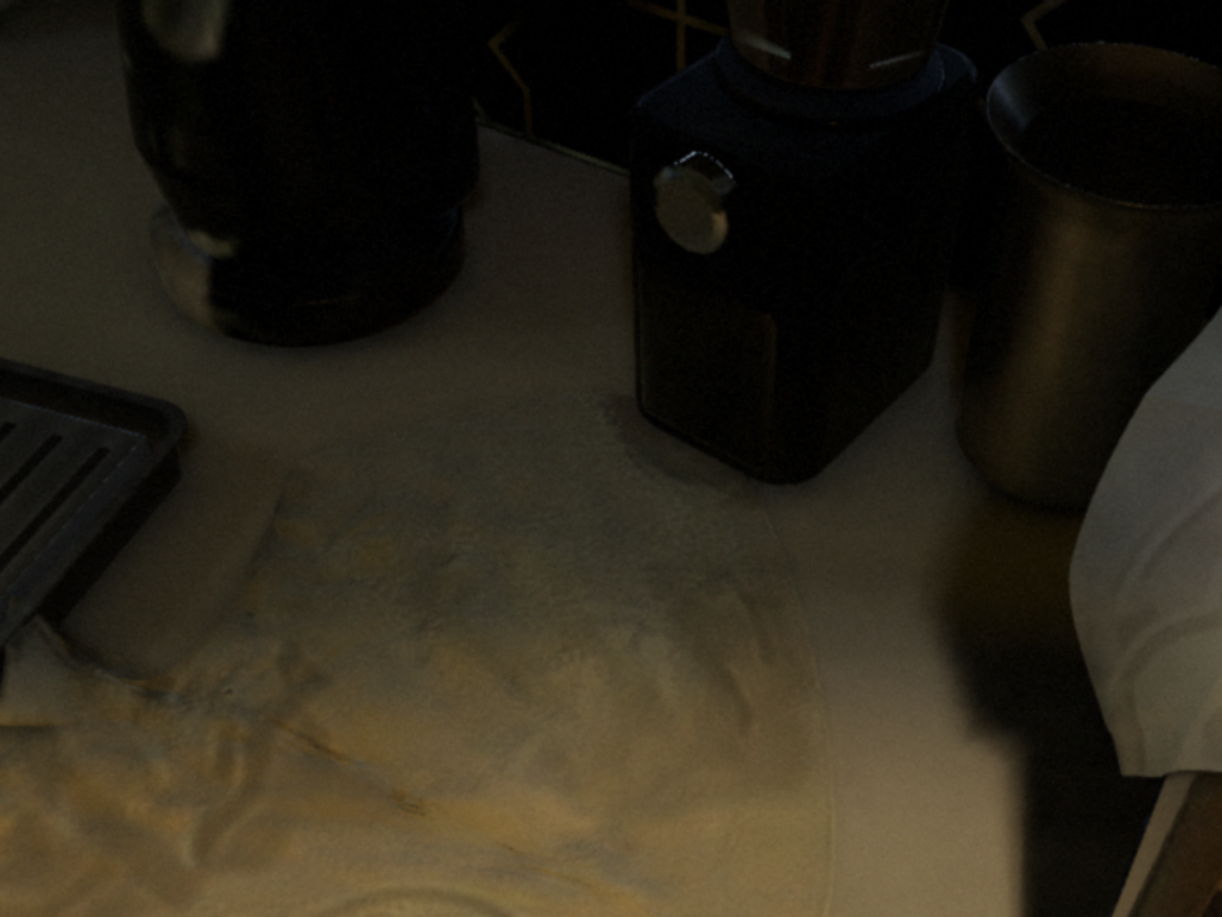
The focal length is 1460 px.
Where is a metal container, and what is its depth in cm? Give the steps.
Position in the image: (1110, 261)
Endpoints: (964, 456), (1176, 53)
Span in the image = sqrt((1176 - 964)^2 + (456 - 53)^2) = 455 px
Real span: about 20.7 cm
Distance = focal length * real span / span in the image = 1460 * 20.7 / 455 = 66.4 cm
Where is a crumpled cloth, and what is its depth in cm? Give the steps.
Position in the image: (478, 658)
Endpoints: (3, 672), (819, 680)
Span in the image = sqrt((819 - 3)^2 + (680 - 672)^2) = 816 px
Real span: about 34.3 cm
Distance = focal length * real span / span in the image = 1460 * 34.3 / 816 = 61.4 cm
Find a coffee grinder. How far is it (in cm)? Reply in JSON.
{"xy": [813, 227], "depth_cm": 61.2}
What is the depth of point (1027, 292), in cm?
65.1
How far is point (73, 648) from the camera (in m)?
0.620
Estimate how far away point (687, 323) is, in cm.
67.6
